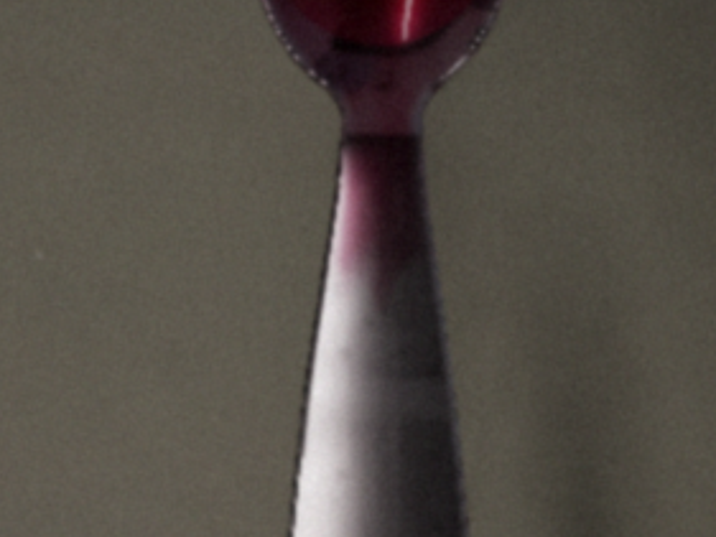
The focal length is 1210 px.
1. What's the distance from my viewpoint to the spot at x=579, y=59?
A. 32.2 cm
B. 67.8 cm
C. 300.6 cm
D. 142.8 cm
A
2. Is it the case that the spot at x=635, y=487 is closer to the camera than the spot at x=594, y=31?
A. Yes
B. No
A
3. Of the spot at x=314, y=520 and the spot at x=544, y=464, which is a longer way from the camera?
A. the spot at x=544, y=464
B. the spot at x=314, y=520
A
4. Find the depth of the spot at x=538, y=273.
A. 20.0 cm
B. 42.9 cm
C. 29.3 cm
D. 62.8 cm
C
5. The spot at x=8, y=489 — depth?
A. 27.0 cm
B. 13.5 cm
A
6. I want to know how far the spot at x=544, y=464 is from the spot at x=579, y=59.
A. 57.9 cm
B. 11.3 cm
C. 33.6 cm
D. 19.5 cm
B
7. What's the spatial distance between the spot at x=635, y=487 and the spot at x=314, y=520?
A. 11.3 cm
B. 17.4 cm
B
